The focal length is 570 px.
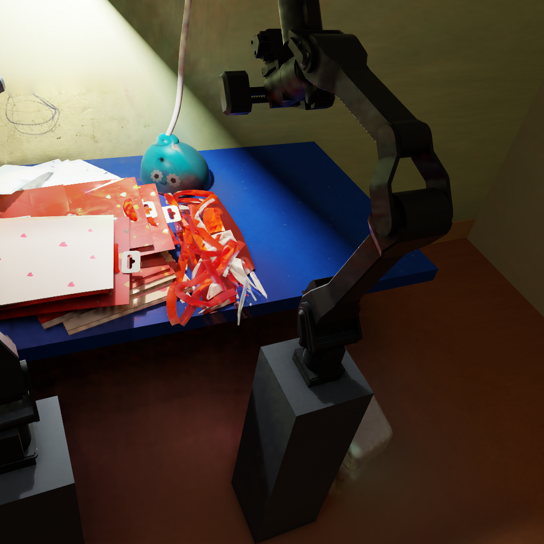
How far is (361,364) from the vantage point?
5.142ft

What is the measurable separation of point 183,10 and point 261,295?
0.59 m

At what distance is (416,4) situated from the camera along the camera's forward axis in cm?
134.2

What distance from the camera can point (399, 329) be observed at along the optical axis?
5.543ft

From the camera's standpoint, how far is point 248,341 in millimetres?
1564

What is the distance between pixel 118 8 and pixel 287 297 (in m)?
0.64

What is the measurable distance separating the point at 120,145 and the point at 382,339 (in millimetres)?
892

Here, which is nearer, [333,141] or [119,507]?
[119,507]

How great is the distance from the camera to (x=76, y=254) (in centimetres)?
91.7

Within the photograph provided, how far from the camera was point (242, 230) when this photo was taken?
1.16m

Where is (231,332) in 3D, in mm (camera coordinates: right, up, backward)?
(-111, -167, -1581)

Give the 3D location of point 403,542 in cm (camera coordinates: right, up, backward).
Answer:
(28.1, -57.8, -121.9)

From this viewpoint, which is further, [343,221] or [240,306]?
[343,221]

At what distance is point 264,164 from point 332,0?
1.271 ft

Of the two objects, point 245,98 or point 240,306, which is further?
point 240,306

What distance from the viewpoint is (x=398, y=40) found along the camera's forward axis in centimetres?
139.0

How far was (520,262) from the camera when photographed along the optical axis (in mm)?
1877
